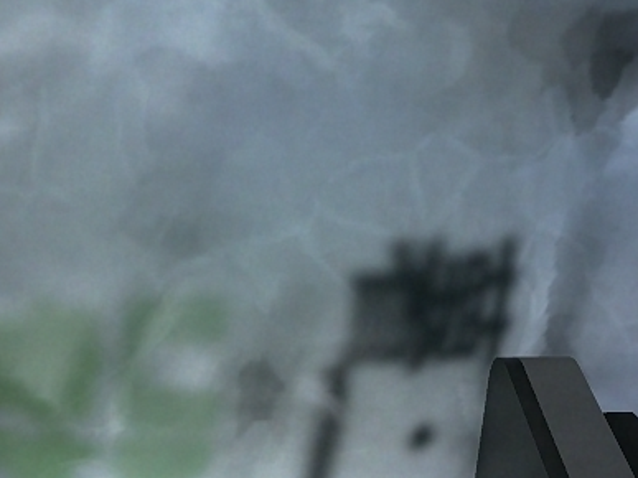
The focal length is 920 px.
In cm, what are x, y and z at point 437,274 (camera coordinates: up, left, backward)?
(-0.3, -1.1, -8.6)

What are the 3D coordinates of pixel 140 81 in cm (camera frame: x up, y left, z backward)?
(1.3, 1.5, -7.8)

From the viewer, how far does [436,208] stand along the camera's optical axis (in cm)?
8.3

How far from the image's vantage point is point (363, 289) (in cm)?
8.5

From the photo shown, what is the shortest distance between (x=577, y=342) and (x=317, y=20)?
0.149ft

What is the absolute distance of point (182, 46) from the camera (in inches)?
3.07

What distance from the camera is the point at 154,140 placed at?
0.256 feet

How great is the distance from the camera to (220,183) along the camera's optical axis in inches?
3.14

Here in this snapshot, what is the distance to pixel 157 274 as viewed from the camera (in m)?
0.081

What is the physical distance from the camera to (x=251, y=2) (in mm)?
78

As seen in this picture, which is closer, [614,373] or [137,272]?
[137,272]

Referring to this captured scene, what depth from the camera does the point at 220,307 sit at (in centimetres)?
8.3

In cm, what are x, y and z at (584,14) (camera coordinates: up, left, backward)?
(2.0, -2.4, -8.5)

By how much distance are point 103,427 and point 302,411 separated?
0.063 feet

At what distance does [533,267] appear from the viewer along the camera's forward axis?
0.302ft

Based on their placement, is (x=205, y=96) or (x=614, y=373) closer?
(x=205, y=96)

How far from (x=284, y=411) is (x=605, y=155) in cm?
4.0

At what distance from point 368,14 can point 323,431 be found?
0.039 m
